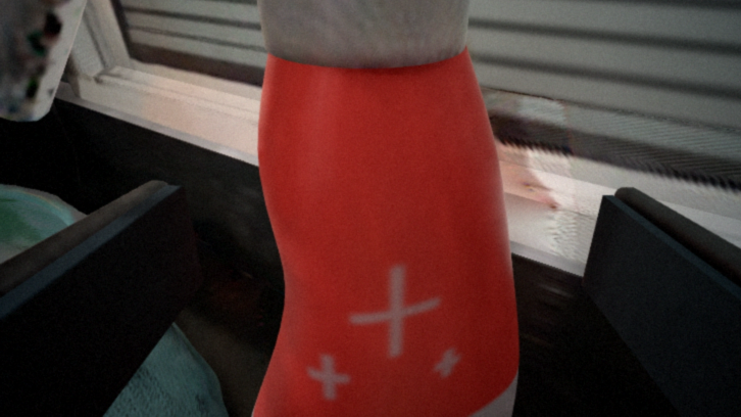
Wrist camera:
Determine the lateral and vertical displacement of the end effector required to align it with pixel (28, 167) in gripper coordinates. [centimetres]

left: 29.9; down: 6.4

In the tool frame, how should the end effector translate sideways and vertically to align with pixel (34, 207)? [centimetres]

left: 20.0; down: 5.3

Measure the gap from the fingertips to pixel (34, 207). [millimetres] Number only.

245

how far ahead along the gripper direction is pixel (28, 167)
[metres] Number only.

0.241

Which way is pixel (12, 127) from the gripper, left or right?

left

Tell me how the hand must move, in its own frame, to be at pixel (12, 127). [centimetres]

left: 29.7; down: 3.1; forward: 23.9

